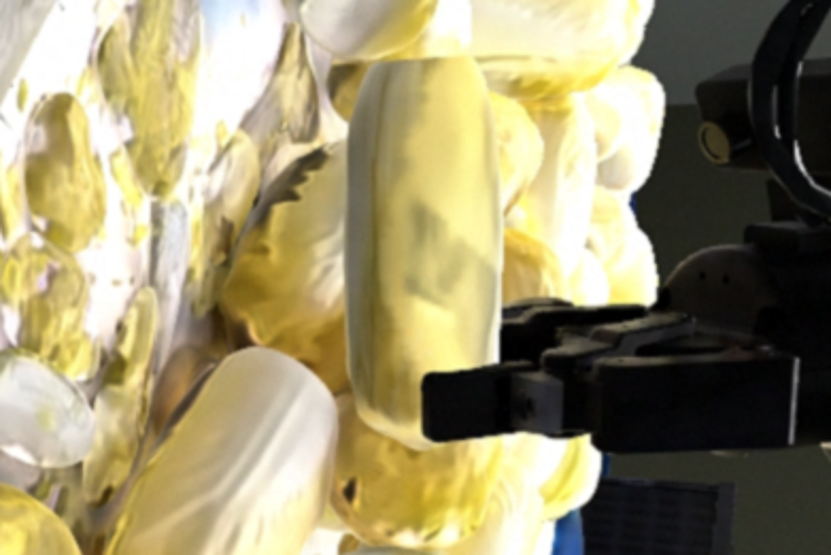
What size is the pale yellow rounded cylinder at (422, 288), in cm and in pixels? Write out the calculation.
True size: about 12.0 cm
Endpoints: (422, 57), (422, 450)
Size in pixels = 450 - 57 = 393 px
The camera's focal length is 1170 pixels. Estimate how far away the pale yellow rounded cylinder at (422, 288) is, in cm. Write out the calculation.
Distance from the camera = focal length * true size / size in pixels = 1170 * 12.0 / 393 = 35.7 cm
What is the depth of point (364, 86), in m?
0.354
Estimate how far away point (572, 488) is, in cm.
76.9
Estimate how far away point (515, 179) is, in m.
0.588
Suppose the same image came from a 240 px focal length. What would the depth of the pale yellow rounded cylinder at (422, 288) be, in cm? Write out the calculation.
Distance from the camera = focal length * true size / size in pixels = 240 * 12.0 / 393 = 7.3 cm
